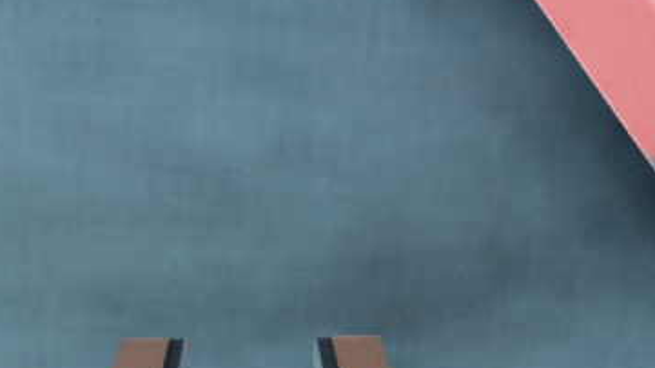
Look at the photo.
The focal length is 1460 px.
Is the spot at (222, 242) less than 0.4 metres from the camera?
Answer:
Yes.
how far between the spot at (236, 109) and the spot at (207, 229)
I need it in metres.
Answer:
0.02 metres.
depth of the spot at (236, 109)
I need it in metres.
Answer:
0.19 metres.
Estimate the distance from the camera to the spot at (340, 303). I need it in metres.
Answer:
0.20 metres.
Distance from the spot at (254, 142) to the spot at (550, 236)? I need it in metres.
Answer:
0.04 metres.
